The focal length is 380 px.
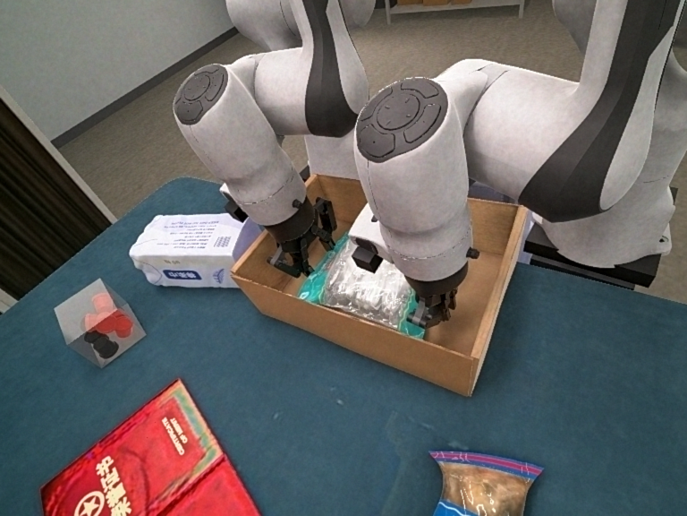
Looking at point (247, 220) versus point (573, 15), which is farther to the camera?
point (247, 220)

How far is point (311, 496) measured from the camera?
0.443 meters

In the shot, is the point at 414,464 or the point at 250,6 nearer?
the point at 414,464

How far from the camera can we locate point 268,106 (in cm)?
43.0

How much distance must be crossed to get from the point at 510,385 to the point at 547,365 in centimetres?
5.6

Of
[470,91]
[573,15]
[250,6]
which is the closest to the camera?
[470,91]

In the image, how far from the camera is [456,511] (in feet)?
1.194

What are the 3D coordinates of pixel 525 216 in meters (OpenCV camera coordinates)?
(0.251, -0.057, 0.519)

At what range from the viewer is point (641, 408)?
1.426ft

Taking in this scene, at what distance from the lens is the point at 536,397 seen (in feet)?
1.528

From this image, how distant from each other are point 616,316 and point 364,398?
1.185 ft

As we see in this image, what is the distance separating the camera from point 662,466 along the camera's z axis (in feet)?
1.299

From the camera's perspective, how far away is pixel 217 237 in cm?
64.5

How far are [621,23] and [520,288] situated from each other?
1.366 ft

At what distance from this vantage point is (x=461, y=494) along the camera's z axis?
1.218 feet

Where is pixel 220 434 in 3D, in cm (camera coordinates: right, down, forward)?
(-16.9, 24.2, 51.6)

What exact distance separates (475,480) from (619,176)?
309 millimetres
